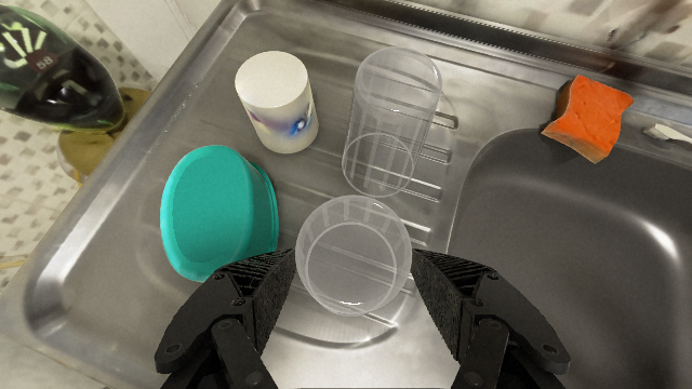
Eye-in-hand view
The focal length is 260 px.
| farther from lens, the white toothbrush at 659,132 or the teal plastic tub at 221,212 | white toothbrush |
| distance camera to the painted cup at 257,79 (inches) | 10 |
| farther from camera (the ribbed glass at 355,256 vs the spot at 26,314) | spot at 26,314 |
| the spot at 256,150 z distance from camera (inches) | 13 |
